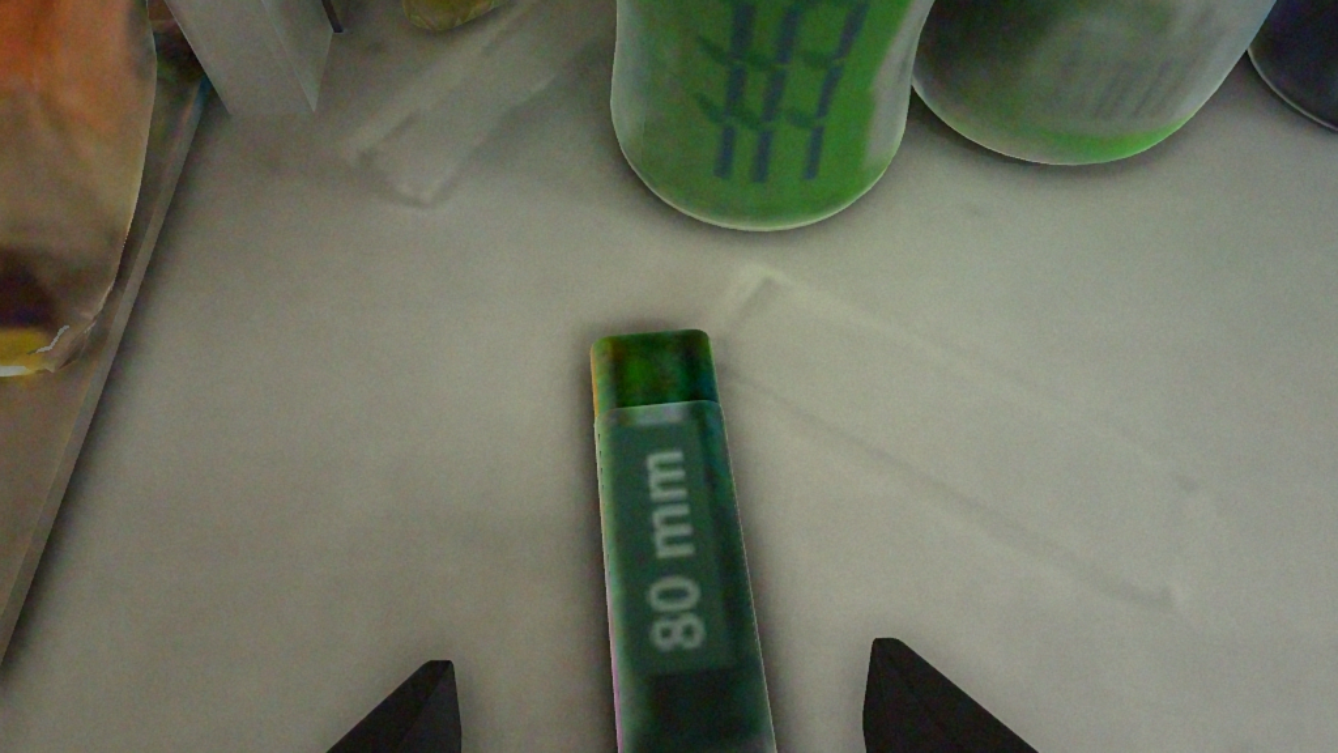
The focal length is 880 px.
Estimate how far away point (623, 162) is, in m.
0.183
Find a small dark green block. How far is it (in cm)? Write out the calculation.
Pixel: (646, 392)
Edge pixels: (603, 552), (743, 539)
Size in the image = sqrt((743 - 603)^2 + (552 - 539)^2) = 141 px
Actual size: about 2.1 cm
Distance = focal length * actual size / size in the image = 880 * 2.1 / 141 = 13.1 cm
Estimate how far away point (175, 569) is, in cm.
14.0
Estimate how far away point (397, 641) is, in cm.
13.4
